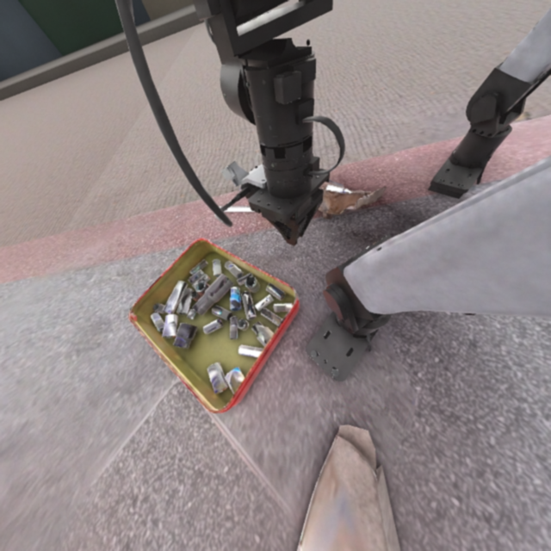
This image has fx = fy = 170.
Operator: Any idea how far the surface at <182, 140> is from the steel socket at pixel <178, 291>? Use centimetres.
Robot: 139.9 centimetres
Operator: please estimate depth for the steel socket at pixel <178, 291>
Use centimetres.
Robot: 39.3 centimetres
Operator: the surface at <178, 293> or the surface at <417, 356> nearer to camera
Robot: The surface at <417, 356>
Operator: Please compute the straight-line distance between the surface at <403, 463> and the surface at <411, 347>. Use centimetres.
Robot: 14.8 centimetres
